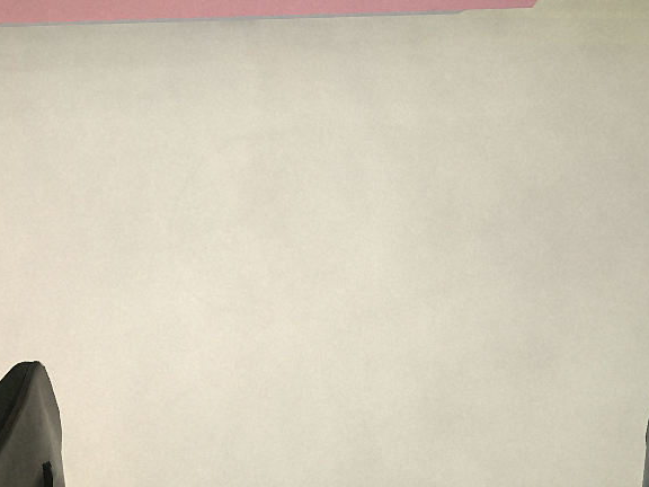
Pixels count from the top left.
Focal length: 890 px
How far from the camera would you say the spot at 631,38 is, in m?

0.451 m

Is the camera more than 0.3 m away from the spot at 339,267?

yep

Depth reading at the spot at 625,346, in m?

0.474 m

